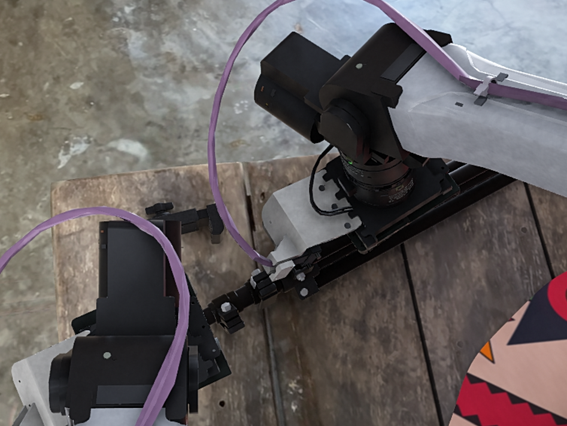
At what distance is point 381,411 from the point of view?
0.827m

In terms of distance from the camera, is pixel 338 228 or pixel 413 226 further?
pixel 413 226

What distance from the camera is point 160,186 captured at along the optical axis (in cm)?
88.0

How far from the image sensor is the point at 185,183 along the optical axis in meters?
0.885

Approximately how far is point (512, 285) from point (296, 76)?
36.2cm

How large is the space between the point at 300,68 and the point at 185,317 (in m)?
0.233

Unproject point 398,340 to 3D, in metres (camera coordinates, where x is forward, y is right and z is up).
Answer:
(0.850, 0.109, -0.121)

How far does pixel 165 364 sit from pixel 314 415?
36.5 cm

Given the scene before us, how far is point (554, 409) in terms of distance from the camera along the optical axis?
32.84 inches

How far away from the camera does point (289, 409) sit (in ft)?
2.692

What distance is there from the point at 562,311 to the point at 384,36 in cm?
40.2

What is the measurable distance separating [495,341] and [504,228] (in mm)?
119

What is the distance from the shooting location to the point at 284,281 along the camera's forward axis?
0.822m

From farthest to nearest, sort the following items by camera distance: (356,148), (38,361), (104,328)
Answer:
(38,361) > (356,148) > (104,328)

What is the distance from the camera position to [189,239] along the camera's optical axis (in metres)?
0.865

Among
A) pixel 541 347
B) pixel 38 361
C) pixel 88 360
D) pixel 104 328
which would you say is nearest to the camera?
pixel 88 360

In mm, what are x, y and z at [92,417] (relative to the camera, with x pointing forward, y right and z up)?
(466, -102, -109)

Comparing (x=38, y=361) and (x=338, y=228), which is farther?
(x=338, y=228)

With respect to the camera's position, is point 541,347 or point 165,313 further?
point 541,347

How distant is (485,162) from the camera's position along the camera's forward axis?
54.0 cm

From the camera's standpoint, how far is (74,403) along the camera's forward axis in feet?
1.541

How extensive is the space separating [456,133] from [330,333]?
1.178 ft

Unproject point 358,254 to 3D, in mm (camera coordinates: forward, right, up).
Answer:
(855, 72, -40)
